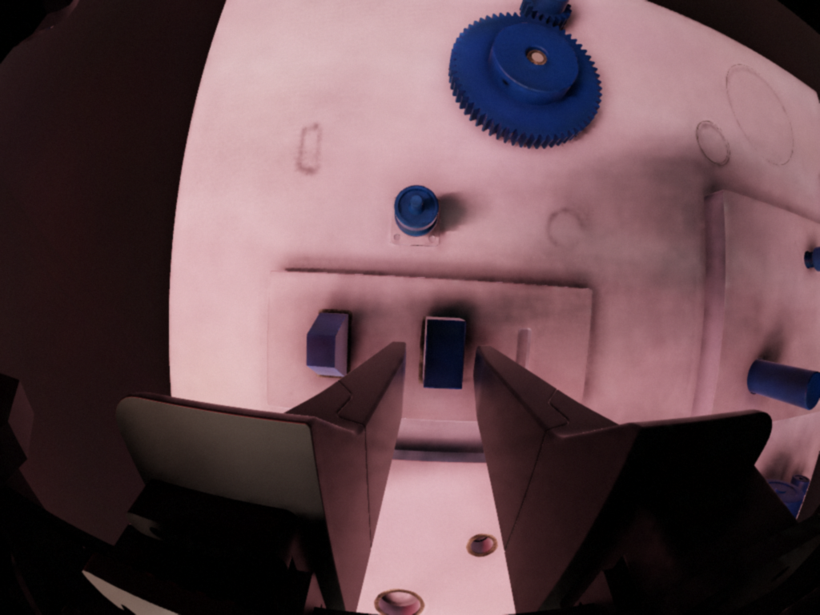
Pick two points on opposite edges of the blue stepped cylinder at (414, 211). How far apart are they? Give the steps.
Physical size: about 1.3 cm
Edges: (394, 211), (438, 211)
Size in the image = 438 - 394 = 44 px
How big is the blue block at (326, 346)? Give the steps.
Physical size: about 2.1 cm
Edges: (326, 375), (328, 313)
Size in the image = sqrt((328 - 326)^2 + (375 - 313)^2) = 62 px
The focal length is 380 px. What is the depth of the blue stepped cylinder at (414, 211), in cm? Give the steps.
Distance = focal length * physical size / size in the image = 380 * 1.3 / 44 = 11.2 cm
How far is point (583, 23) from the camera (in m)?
0.131
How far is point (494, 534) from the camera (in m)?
0.131
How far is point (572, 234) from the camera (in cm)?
13.5
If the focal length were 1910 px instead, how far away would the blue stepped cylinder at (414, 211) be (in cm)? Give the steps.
Distance = focal length * physical size / size in the image = 1910 * 1.3 / 44 = 56.4 cm
